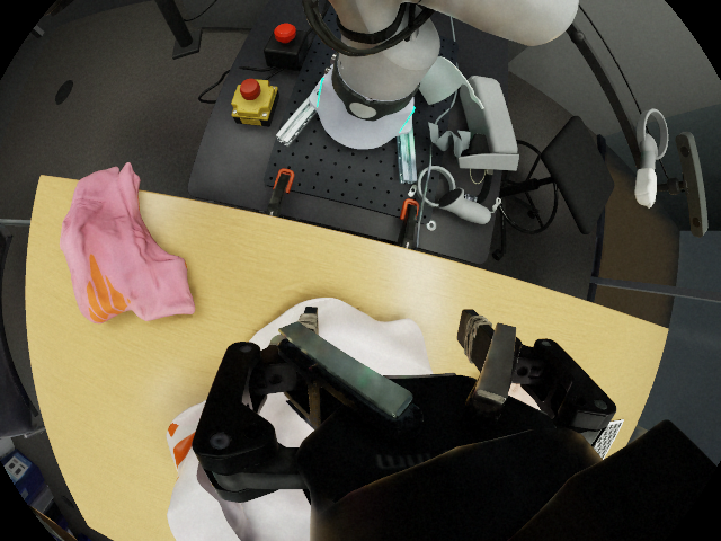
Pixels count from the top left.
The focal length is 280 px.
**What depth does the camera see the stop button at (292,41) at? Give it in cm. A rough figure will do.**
Looks like 38 cm.

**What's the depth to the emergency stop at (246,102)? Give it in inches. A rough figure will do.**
I'd estimate 15 in.

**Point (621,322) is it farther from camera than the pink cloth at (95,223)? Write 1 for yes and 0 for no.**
1

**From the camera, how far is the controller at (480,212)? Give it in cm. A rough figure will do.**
It's roughly 48 cm from the lens.

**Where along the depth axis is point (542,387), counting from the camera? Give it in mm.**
112 mm, roughly.

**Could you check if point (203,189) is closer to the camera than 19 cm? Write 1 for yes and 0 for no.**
0

